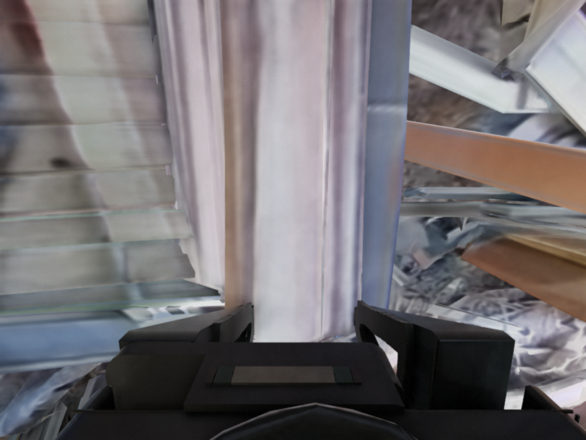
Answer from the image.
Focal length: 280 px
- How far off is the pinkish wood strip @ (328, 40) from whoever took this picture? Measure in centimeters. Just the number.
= 12.8
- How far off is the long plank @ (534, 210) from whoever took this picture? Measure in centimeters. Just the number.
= 31.1
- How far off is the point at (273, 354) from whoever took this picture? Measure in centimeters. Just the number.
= 6.9
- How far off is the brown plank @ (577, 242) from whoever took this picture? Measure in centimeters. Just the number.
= 34.7
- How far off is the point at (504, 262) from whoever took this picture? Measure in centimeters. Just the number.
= 50.1
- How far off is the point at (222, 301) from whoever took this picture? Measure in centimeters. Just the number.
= 15.6
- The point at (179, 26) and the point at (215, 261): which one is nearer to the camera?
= point at (179, 26)
